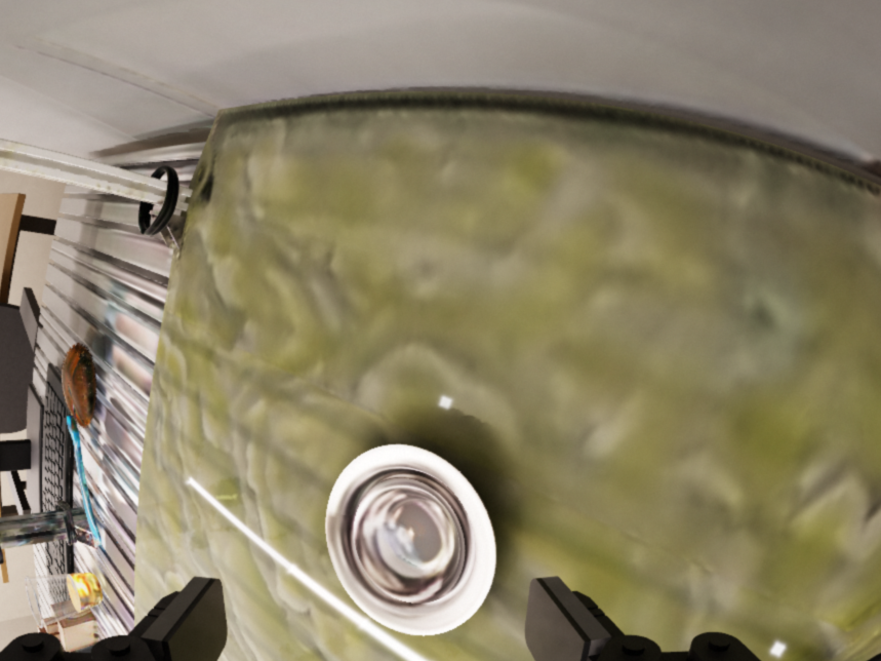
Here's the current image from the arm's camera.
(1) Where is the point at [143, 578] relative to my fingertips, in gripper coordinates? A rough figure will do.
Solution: 26 cm left, then 16 cm down, then 32 cm forward
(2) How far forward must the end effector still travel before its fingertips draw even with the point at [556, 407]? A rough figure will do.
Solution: 8 cm
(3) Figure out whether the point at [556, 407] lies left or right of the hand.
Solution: right
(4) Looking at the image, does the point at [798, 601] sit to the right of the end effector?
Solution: yep
